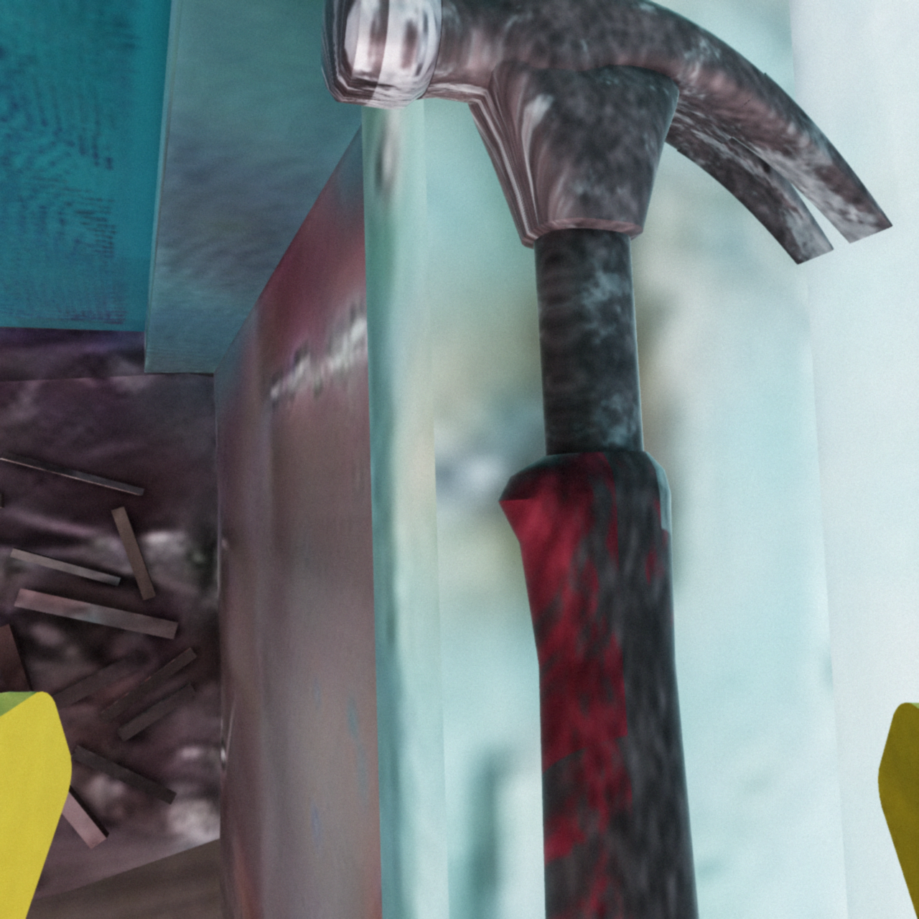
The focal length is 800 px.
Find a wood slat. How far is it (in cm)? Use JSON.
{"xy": [133, 779], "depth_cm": 82.0}
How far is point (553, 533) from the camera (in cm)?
15.8
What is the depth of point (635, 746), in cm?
15.8
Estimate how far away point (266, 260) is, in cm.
52.0
